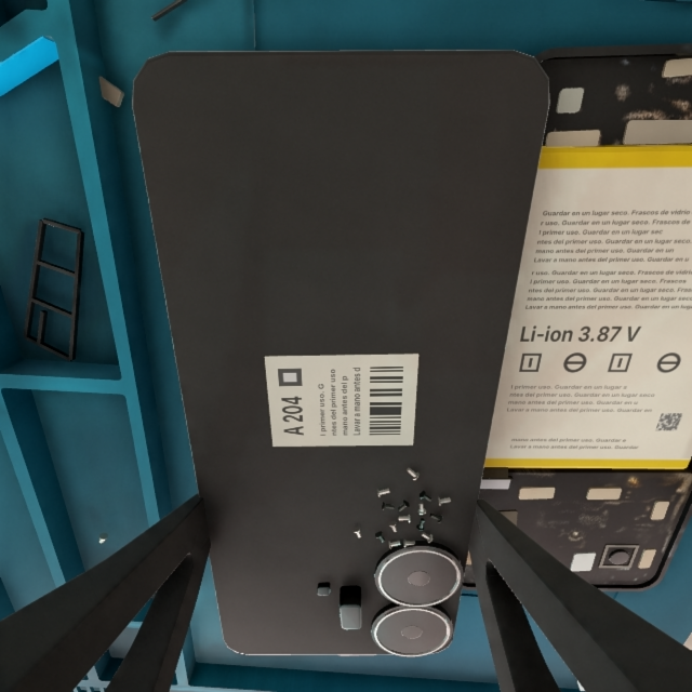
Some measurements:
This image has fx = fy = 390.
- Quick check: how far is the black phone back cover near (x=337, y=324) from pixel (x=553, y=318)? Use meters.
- Close to 0.058 meters.
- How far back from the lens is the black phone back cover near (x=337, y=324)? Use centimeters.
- Looks like 8.2 centimeters.
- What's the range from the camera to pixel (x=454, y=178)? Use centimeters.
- Its depth is about 7.1 centimeters.
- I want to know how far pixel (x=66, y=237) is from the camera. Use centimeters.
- Pixel (x=66, y=237) sits about 10.2 centimeters away.
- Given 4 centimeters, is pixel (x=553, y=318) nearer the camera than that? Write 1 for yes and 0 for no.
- 0
